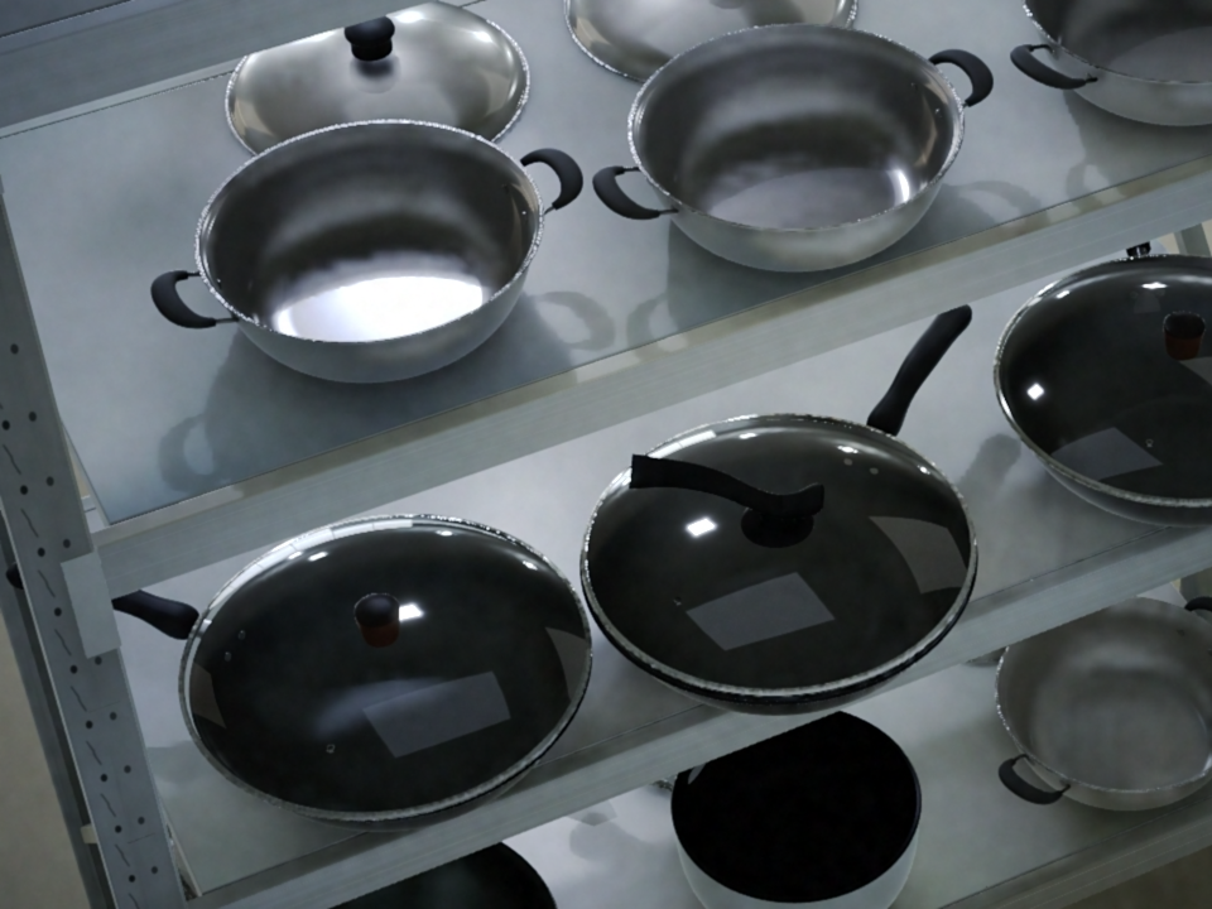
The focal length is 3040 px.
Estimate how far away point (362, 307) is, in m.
2.280
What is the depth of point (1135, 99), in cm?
237.3
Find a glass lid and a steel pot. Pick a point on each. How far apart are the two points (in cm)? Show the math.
Glass lid: pixel (835, 527), depth ≈ 251.9 cm
Steel pot: pixel (438, 229), depth ≈ 233.9 cm
Gap in the image plane ≈ 38.5 cm
Depth gap = 251.9 − 233.9 = 18.0 cm
Straight-line distance = √(gap in the image plane² + depth gap²) = √(38.5² + 18.0²) = 42.5 cm
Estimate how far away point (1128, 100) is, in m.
2.378
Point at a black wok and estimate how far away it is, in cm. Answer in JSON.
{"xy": [436, 814], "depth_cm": 236.3}
